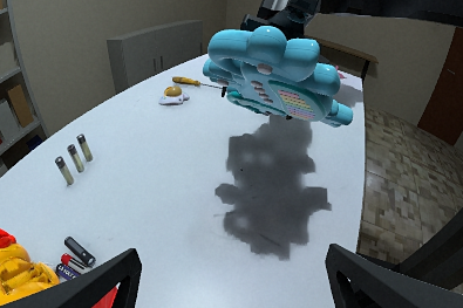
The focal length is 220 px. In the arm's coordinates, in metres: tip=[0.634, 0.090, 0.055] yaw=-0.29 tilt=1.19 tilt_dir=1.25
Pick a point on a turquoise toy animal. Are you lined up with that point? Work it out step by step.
Turquoise toy animal: at (281, 81)
Where the gripper would land if it went straight down: (226, 306)
Gap right in the image ≈ 0.033 m
Gap up in the image ≈ 0.104 m
Image right, in the arm's axes = (cos(yaw), sin(yaw)) = (cos(-0.29), sin(-0.29)) = (0.958, -0.286)
Image up, in the arm's axes = (-sin(yaw), cos(yaw)) = (0.286, 0.958)
Move = gap right · image right + gap up · image up = 0.033 · (0.958, -0.286) + 0.104 · (0.286, 0.958) = (0.061, 0.090) m
Goal = tip + move = (0.634, 0.090) + (0.061, 0.090) = (0.695, 0.180) m
Length of the move = √(0.061² + 0.090²) = 0.109 m
Lined up (within 0.02 m)? 0.109 ≥ 0.02, so no
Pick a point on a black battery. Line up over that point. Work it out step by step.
Black battery: at (81, 253)
Where the gripper would land if it went straight down: (226, 306)
Gap right in the image ≈ -0.165 m
Gap up in the image ≈ 0.036 m
Image right, in the arm's axes = (cos(yaw), sin(yaw)) = (cos(-0.29), sin(-0.29)) = (0.958, -0.286)
Image up, in the arm's axes = (-sin(yaw), cos(yaw)) = (0.286, 0.958)
Move = gap right · image right + gap up · image up = -0.165 · (0.958, -0.286) + 0.036 · (0.286, 0.958) = (-0.148, 0.082) m
Goal = tip + move = (0.634, 0.090) + (-0.148, 0.082) = (0.486, 0.172) m
Length of the move = √((-0.148)² + 0.082²) = 0.169 m
Already lined up (within 0.02 m)? 0.169 ≥ 0.02, so no
